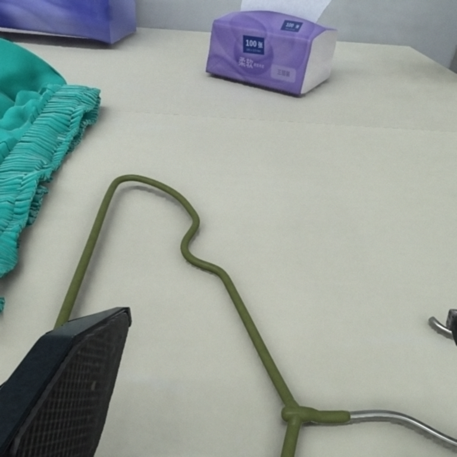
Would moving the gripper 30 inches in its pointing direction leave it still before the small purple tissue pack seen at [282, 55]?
No.
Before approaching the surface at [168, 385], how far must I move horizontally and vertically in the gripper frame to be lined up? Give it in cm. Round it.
The gripper should go 4 centimeters left and 4 centimeters down.
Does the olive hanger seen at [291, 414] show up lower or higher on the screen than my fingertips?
In the picture, the olive hanger seen at [291, 414] appears lower than the fingertips.
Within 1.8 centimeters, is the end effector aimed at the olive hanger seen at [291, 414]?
No.
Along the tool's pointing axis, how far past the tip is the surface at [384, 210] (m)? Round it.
Something like 0.15 meters.
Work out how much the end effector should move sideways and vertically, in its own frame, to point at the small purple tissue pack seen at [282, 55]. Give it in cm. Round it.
Move 2 centimeters right and 8 centimeters up.
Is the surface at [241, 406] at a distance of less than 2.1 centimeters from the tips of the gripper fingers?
No.
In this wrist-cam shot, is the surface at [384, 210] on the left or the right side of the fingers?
right
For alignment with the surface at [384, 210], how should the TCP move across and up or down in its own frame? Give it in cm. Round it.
Shift 7 centimeters right and 2 centimeters down.
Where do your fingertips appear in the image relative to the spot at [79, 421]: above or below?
The fingertips appear above the spot at [79, 421] in the image.
